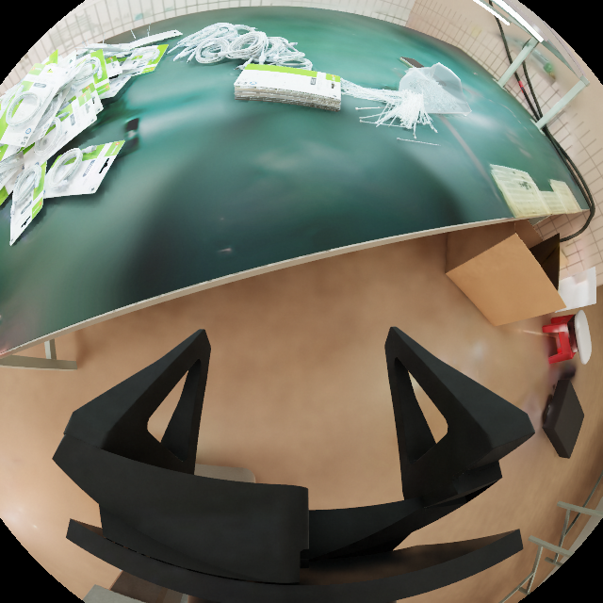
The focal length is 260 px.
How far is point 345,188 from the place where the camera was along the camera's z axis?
0.305 metres

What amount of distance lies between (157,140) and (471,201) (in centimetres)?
51.4

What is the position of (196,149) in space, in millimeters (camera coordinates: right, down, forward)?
(-146, -211, 291)

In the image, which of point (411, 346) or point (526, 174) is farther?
point (526, 174)

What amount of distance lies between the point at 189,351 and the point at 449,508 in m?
0.125

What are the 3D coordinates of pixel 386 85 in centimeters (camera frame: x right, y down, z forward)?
(19.3, -48.9, 41.0)

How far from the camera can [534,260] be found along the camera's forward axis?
703mm

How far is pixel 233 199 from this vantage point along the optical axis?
279 millimetres

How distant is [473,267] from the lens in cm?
99.4

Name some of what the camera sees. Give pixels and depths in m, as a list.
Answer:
- brown cardboard box (513, 268): 0.817 m
- packaged cable (76, 181): 0.241 m

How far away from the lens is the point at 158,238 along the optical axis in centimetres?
25.4

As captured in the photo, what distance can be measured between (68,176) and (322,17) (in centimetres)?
105.6

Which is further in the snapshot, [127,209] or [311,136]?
[311,136]

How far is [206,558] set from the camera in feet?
0.094

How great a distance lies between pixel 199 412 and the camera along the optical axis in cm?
10.5

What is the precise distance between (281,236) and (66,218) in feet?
1.040

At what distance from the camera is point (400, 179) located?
12.88 inches

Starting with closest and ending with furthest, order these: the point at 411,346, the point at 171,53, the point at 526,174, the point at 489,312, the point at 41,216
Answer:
the point at 411,346
the point at 41,216
the point at 171,53
the point at 526,174
the point at 489,312
